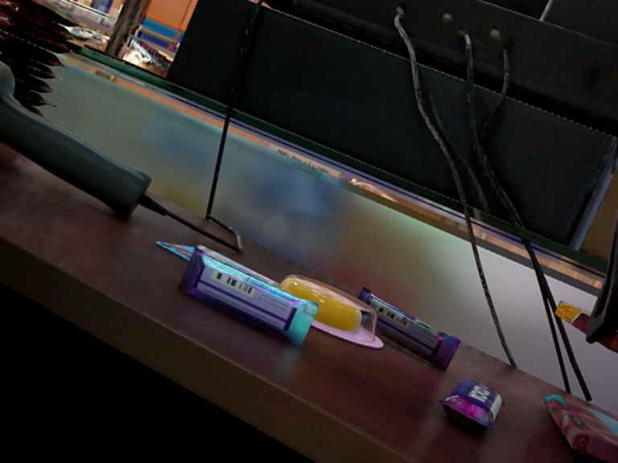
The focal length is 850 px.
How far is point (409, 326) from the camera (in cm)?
55.2
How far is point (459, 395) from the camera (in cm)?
41.9
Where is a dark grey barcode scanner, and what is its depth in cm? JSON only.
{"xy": [55, 145], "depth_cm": 58.1}
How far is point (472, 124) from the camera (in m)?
0.72
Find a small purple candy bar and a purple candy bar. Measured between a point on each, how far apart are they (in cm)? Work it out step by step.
Small purple candy bar: pixel (479, 399), depth ≈ 42.8 cm
Purple candy bar: pixel (196, 276), depth ≈ 44.3 cm
Difference in the image plane ≈ 15.6 cm
Depth difference = 44.3 - 42.8 = 1.5 cm
Distance = √(difference in the image plane² + depth difference²) = √(15.6² + 1.5²) = 15.7 cm
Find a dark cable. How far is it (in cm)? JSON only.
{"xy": [257, 7], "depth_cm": 79.8}
